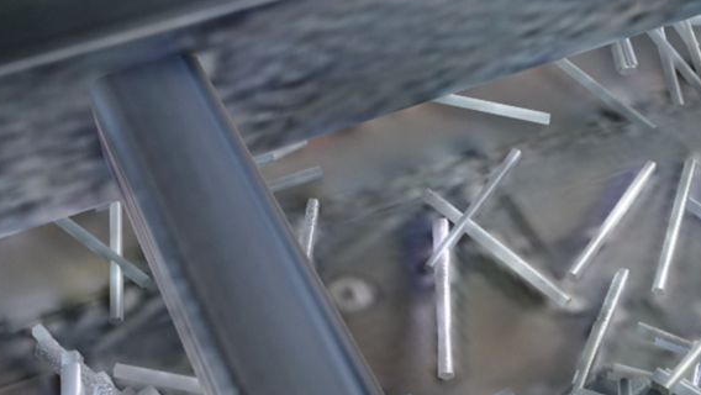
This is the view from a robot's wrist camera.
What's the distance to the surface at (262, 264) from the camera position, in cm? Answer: That's 16.9 centimeters.
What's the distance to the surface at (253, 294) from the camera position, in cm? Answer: That's 16.5 centimeters.
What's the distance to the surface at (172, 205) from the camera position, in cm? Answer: That's 17.7 centimeters.
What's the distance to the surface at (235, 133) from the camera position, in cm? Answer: That's 18.9 centimeters.
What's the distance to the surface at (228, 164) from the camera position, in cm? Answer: That's 18.3 centimeters.
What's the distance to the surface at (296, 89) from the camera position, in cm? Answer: That's 21.9 centimeters.
